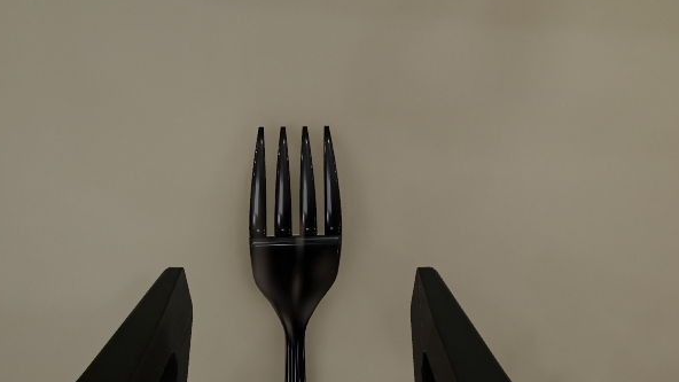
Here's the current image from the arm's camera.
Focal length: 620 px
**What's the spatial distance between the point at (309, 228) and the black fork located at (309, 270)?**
0.5 inches

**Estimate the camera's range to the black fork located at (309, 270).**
6.4 inches

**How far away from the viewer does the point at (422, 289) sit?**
4.3 inches

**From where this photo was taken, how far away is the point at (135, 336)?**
3.7 inches

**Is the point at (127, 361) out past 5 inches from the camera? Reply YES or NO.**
NO

